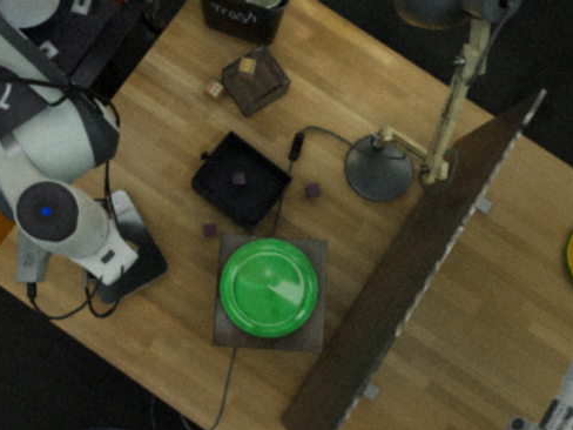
### Test: the black open box at <207, 182> width greater than 8 cm?
Yes.

### What's the green plate at <254, 286>'s width?
It's about 17.3 cm across.

### I want to know how far the green plate at <254, 286> is from the camera.
Roughly 90.6 cm.

